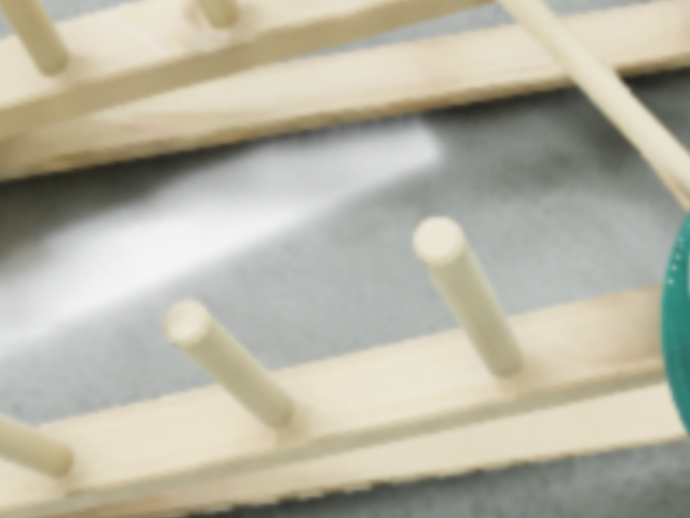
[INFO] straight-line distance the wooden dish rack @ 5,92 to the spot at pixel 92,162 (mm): 51
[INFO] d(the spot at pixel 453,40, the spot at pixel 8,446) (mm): 178
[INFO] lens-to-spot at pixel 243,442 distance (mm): 482
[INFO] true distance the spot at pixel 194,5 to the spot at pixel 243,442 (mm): 117
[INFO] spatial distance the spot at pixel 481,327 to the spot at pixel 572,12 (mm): 182
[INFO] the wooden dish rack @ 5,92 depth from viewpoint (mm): 532
